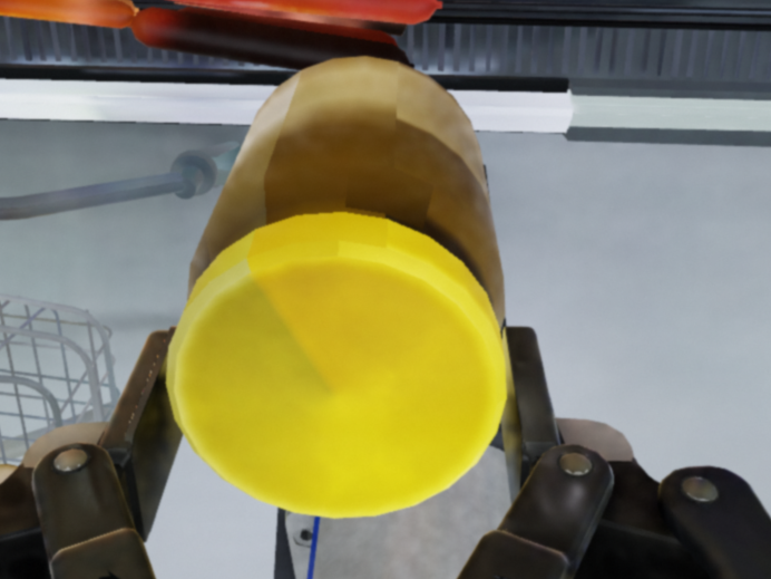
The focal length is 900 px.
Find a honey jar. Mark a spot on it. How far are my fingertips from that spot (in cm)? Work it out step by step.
Where the fingertips would meet: pixel (344, 350), depth ≈ 19.1 cm
Honey jar: pixel (354, 161), depth ≈ 18.0 cm
Ahead = object depth - fingertip depth = 18.0 - 19.1 = -1.1 cm
Right of the fingertips ≈ 0.3 cm
Down from the fingertips ≈ -4.0 cm
Distance = √(ahead² + right² + down²) = √((-1.1)² + 0.3² + (-4.0)²) = 4.2 cm
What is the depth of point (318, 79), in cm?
23.2
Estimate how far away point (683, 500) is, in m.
0.132
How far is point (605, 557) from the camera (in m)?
0.138
